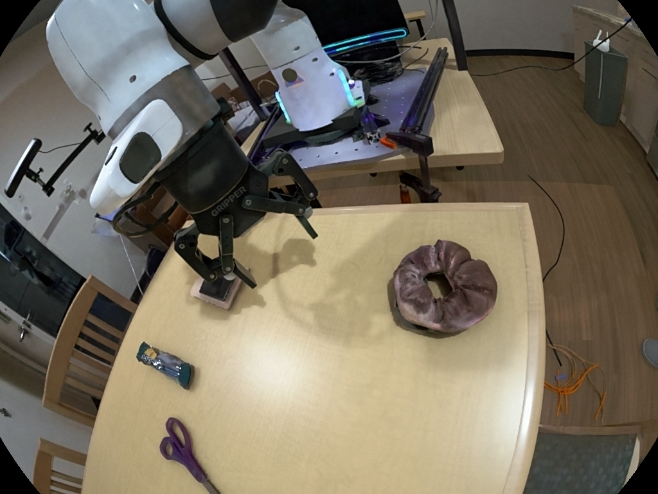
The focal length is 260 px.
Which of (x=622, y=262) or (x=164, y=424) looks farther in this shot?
(x=622, y=262)

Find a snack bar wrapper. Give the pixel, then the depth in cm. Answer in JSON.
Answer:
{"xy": [183, 372], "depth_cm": 32.0}

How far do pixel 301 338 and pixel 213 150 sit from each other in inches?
9.06

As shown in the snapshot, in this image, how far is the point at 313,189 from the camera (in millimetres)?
258

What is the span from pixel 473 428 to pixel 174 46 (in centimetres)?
43.5

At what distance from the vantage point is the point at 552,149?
3.853 ft

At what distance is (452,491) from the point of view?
141 mm

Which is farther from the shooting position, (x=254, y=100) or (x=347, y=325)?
(x=254, y=100)

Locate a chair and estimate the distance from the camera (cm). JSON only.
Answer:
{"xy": [64, 347], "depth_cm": 45.9}

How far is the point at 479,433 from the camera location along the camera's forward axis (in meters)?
0.167

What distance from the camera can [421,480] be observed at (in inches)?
6.31

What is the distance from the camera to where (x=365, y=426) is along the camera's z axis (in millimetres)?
215

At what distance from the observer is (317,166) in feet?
1.553

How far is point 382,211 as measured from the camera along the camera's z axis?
1.226 ft

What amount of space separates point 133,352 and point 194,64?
54.2 centimetres

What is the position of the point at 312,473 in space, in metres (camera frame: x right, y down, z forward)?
(-0.017, 0.233, 0.198)

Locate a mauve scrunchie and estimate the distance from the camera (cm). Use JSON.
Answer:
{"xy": [467, 285], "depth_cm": 22.8}

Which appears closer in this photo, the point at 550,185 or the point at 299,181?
the point at 299,181

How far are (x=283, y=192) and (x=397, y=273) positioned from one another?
15.40 inches

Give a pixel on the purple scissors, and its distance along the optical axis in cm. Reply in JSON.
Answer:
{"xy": [180, 452], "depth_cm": 24.4}

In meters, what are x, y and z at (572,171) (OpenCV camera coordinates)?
(1.448, -0.448, 1.028)
